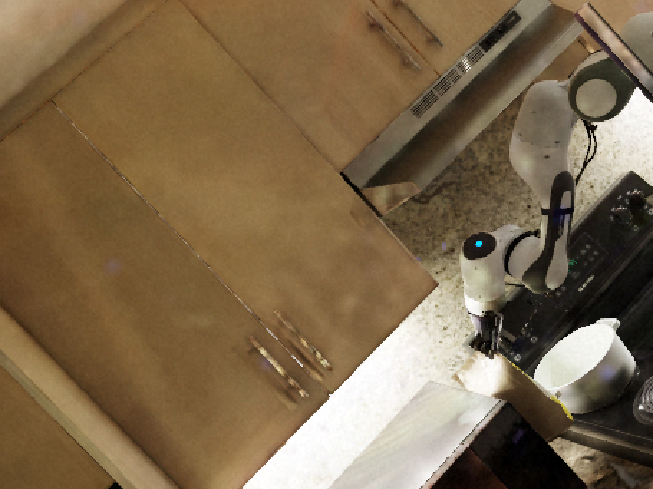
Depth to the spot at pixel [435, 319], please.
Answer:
Maybe 2.21 meters.
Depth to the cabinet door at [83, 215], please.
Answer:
Maybe 1.69 meters.
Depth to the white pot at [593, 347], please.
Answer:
Maybe 2.11 meters.
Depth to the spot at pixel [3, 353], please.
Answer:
Maybe 1.29 meters.
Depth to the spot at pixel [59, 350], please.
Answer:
Maybe 1.66 meters.
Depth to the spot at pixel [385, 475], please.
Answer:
Maybe 1.84 meters.
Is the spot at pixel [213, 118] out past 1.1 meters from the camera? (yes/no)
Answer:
yes
